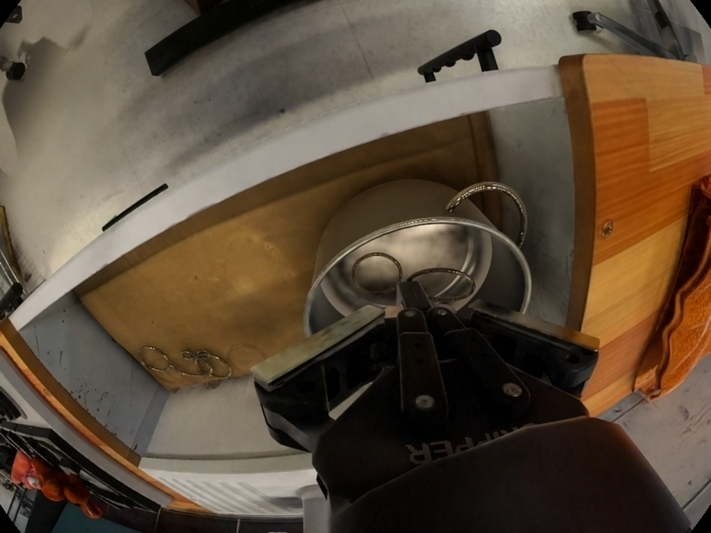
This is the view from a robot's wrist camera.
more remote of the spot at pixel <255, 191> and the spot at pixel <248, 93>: The spot at pixel <248, 93>.
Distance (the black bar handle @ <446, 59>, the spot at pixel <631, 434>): 39cm.
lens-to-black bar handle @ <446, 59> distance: 24cm.
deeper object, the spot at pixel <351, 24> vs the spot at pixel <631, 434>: The spot at pixel <351, 24>.
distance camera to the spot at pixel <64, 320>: 15cm.
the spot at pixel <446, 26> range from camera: 47cm.
